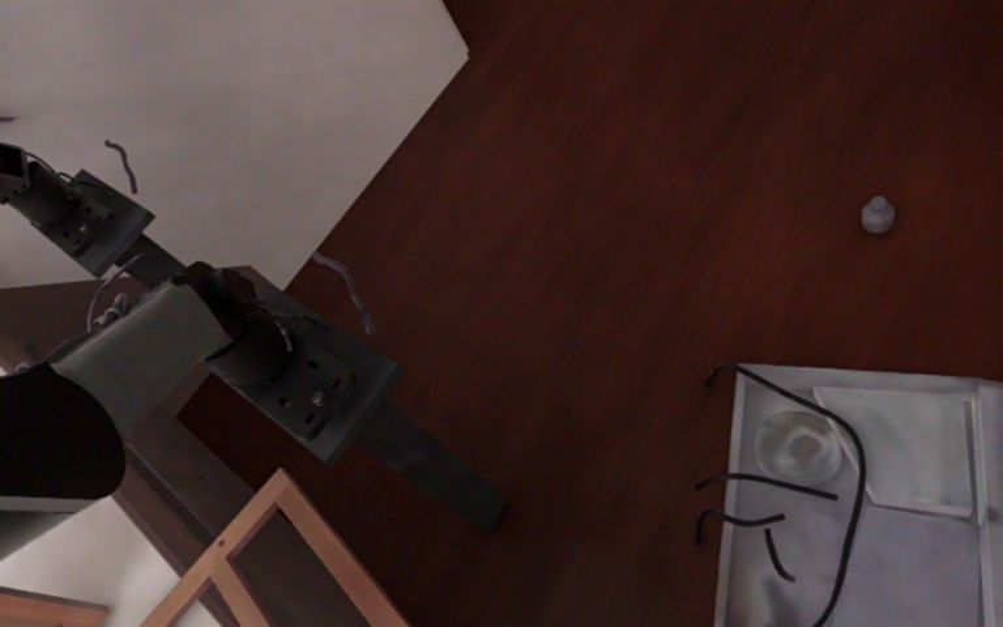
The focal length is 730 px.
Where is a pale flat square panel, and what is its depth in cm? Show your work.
Location: (899, 461)
Edges: (889, 497), (897, 392)
Span in the image = √((897 − 889)² + (497 − 392)²) = 105 px
True span ≈ 13.0 cm
Depth = focal length × true span / span in the image = 730 × 13.0 / 105 = 90.4 cm
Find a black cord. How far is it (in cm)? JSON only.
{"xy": [836, 594], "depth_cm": 80.1}
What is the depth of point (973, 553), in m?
0.775
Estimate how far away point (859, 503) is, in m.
0.838
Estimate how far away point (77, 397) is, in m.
0.330
